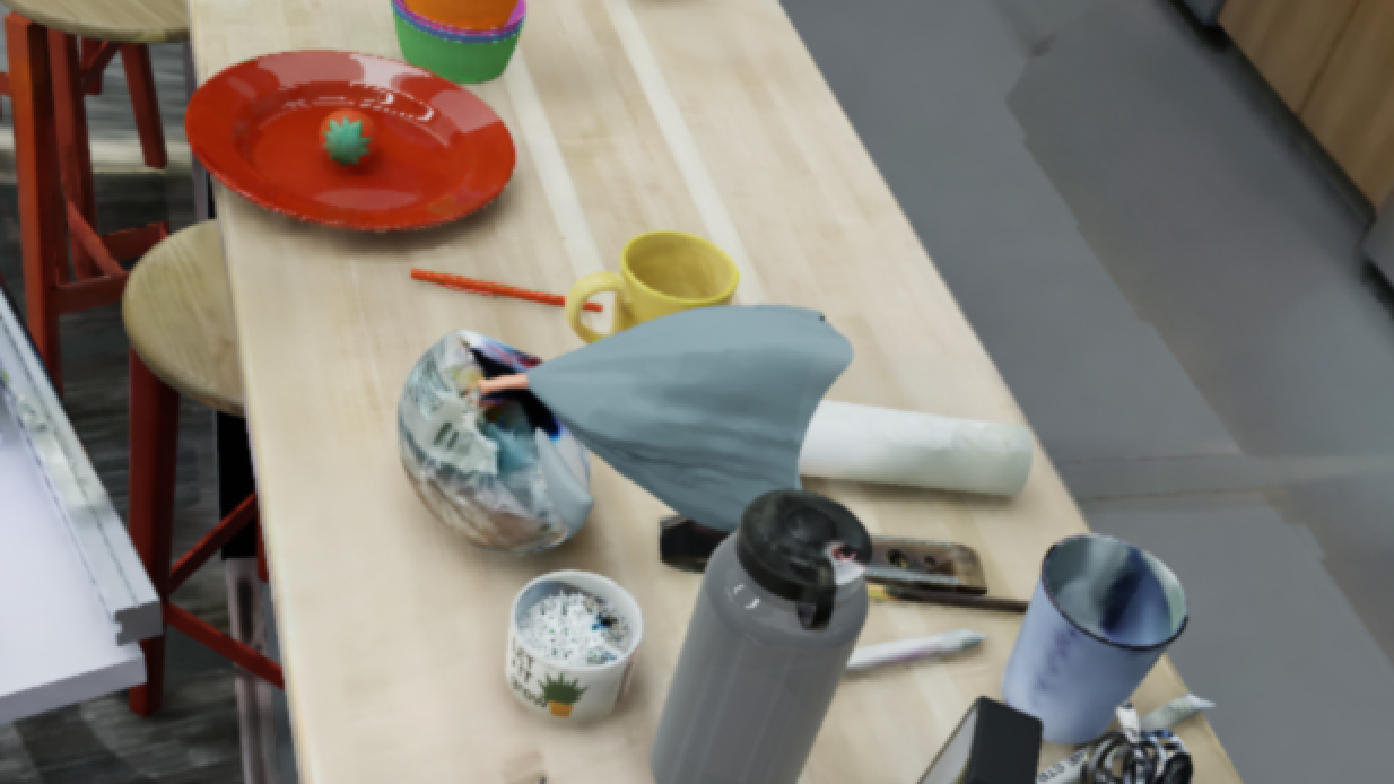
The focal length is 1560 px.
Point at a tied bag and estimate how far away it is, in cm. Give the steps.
Position in the image: (706, 453)
Edge pixels: (400, 451), (815, 411)
Apparent span = sqrt((815 - 400)^2 + (451 - 411)^2) = 417 px
Real span: about 26.7 cm
Distance from the camera = focal length * real span / apparent span = 1560 * 26.7 / 417 = 99.9 cm
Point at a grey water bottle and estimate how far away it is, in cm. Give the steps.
Position in the image: (728, 676)
Edge pixels: (677, 663), (826, 716)
Apparent span = sqrt((826 - 677)^2 + (716 - 663)^2) = 158 px
Real span: about 8.9 cm
Distance from the camera = focal length * real span / apparent span = 1560 * 8.9 / 158 = 87.9 cm
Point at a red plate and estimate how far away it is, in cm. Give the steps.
Position in the image: (251, 147)
Edge pixels: (185, 119), (514, 161)
Apparent span = sqrt((514 - 185)^2 + (161 - 119)^2) = 332 px
Real span: about 25.7 cm
Distance from the camera = focal length * real span / apparent span = 1560 * 25.7 / 332 = 120.8 cm
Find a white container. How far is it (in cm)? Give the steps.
Position in the image: (550, 663)
Edge pixels: (566, 720), (582, 571)
Apparent span = sqrt((582 - 566)^2 + (720 - 571)^2) = 150 px
Real span: about 9.3 cm
Distance from the camera = focal length * real span / apparent span = 1560 * 9.3 / 150 = 96.7 cm
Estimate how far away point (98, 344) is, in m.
2.408
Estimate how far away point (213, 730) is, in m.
2.006
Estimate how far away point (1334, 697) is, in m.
2.619
